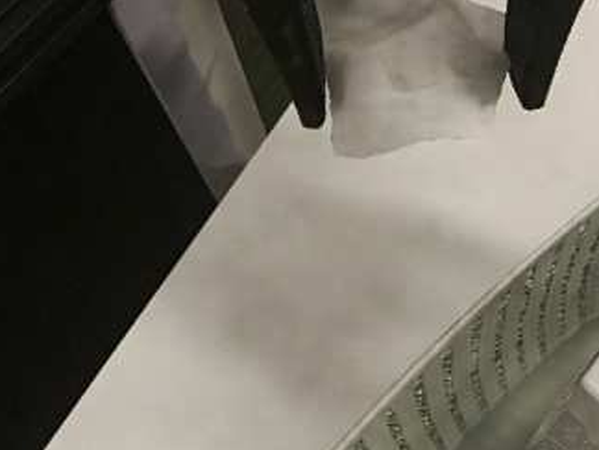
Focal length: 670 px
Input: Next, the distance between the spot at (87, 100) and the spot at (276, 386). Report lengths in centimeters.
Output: 29.4 cm
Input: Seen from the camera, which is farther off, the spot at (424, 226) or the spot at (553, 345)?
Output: The spot at (424, 226)
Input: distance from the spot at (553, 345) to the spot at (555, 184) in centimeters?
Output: 8.3 cm
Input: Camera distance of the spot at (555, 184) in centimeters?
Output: 29.2 cm
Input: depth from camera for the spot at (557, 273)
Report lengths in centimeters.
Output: 20.4 cm
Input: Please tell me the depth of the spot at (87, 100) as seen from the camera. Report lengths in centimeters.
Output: 49.1 cm
